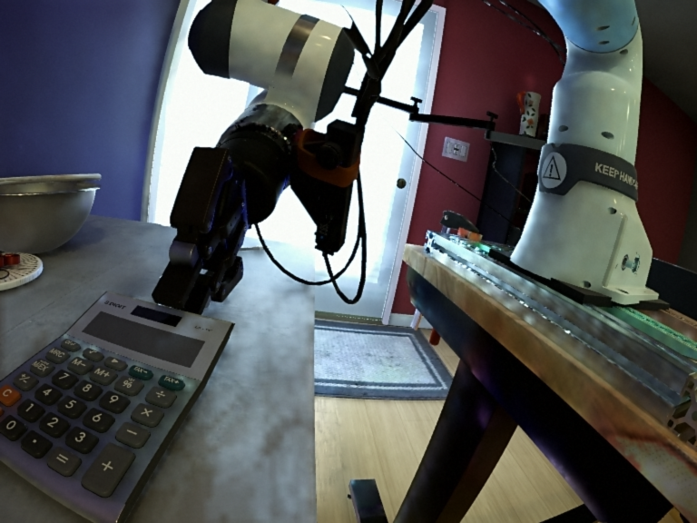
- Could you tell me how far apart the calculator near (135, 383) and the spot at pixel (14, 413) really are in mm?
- 67 mm
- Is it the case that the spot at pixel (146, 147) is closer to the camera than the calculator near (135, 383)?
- no
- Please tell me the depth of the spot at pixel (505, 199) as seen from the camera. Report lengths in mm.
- About 1761 mm from the camera.
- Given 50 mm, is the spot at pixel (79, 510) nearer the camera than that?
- no
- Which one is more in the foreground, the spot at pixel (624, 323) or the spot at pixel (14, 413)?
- That's the spot at pixel (14, 413).
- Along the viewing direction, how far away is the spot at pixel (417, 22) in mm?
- Somewhere near 158 mm.
